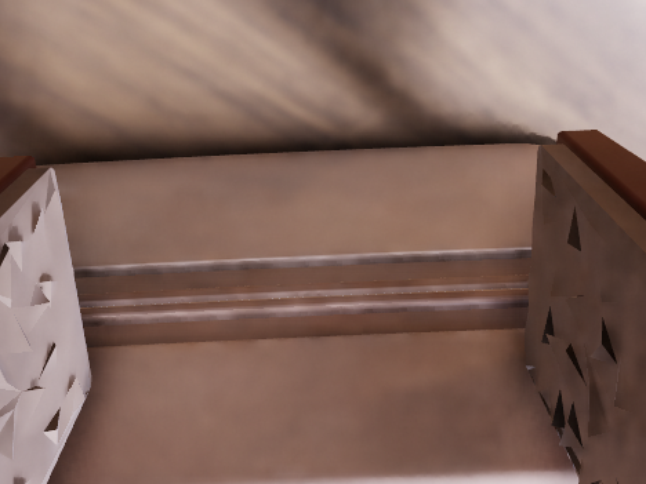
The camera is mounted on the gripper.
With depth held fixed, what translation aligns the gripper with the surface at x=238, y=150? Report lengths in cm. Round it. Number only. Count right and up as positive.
(-1, 0)
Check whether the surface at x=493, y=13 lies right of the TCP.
yes
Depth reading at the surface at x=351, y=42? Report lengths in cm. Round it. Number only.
9
